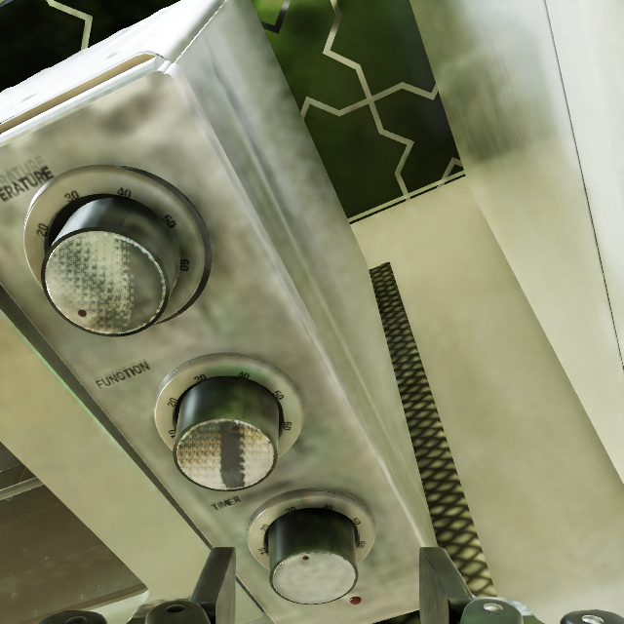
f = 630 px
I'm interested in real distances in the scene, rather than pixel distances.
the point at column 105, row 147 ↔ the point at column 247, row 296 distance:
5.1 centimeters.
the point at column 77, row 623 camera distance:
12.4 centimeters.
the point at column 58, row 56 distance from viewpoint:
55.1 centimeters.
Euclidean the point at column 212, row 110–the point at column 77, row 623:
12.9 centimeters.
